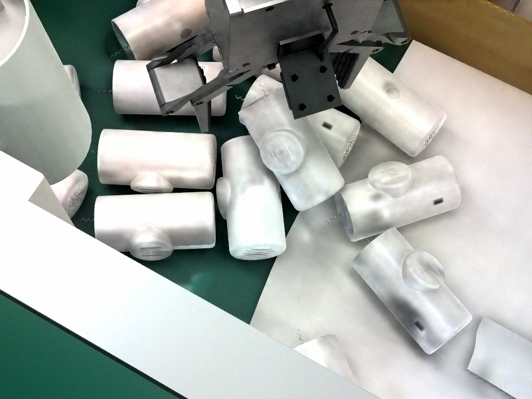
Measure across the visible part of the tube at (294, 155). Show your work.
True size ~ 9.3 cm
Edges: (260, 97), (321, 202)
Size in the image = sqrt((321 - 260)**2 + (202 - 97)**2) = 121 px
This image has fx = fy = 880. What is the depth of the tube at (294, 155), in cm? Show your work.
Depth = focal length * true size / size in the image = 880 * 9.3 / 121 = 67.6 cm
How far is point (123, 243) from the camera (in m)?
0.684
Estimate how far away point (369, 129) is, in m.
0.753
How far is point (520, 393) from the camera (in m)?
0.672
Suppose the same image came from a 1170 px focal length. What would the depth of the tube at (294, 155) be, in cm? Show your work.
Depth = focal length * true size / size in the image = 1170 * 9.3 / 121 = 89.9 cm
